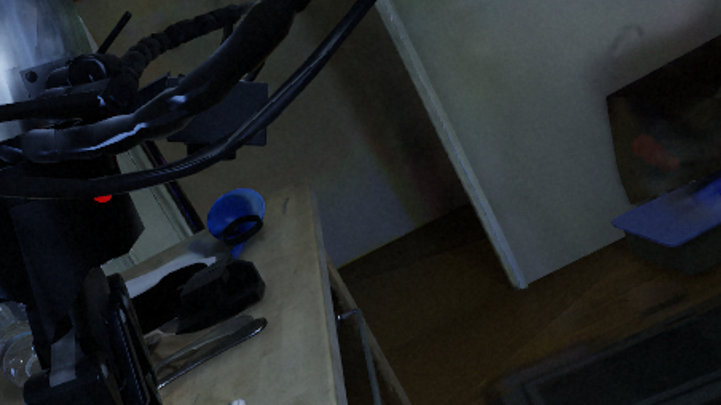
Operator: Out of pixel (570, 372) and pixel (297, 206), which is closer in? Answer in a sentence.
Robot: It looks like pixel (297, 206) is nearer.
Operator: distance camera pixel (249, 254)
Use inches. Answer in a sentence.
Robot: I'd estimate 42.9 inches.
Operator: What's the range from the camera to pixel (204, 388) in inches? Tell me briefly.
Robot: Maybe 30.2 inches.
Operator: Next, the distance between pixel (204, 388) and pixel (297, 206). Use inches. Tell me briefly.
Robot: Estimated: 18.0 inches.
